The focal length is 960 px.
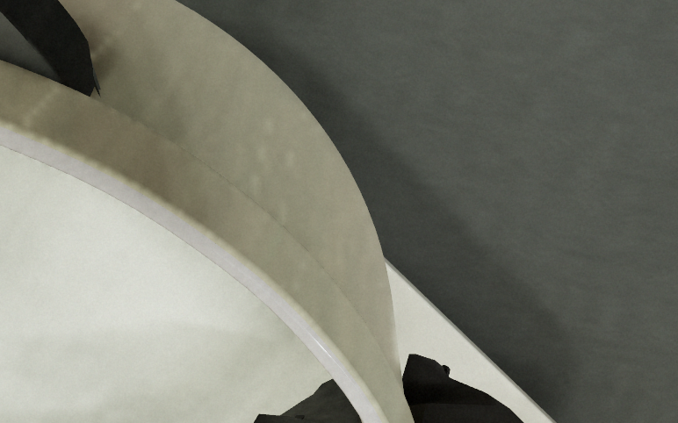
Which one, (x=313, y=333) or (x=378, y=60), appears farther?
(x=378, y=60)

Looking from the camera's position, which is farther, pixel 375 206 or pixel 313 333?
pixel 375 206

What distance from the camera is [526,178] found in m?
0.219

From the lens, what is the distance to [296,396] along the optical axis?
0.153 m

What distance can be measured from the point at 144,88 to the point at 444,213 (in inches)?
5.61

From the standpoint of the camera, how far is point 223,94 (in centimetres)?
9.9

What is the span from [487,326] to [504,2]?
0.083m

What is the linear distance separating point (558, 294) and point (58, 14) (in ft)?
0.576

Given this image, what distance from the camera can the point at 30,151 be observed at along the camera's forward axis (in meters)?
0.071

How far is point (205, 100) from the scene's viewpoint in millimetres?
95

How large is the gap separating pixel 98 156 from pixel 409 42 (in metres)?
0.138

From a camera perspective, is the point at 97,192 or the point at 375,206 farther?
the point at 375,206

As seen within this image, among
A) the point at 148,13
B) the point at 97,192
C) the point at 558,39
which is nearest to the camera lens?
the point at 148,13

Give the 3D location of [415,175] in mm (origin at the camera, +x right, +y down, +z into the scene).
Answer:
(18, -8, 219)

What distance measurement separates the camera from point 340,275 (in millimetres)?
94

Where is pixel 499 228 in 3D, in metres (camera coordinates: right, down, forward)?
(0.038, 0.004, 0.226)

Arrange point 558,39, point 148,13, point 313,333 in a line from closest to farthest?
point 313,333
point 148,13
point 558,39

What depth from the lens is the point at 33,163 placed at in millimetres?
135

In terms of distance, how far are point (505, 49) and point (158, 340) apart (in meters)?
0.099

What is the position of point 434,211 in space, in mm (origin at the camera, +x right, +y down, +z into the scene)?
(22, 0, 224)

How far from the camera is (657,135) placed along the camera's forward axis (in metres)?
0.214

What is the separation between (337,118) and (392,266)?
0.128 ft

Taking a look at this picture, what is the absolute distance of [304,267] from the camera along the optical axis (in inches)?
3.26
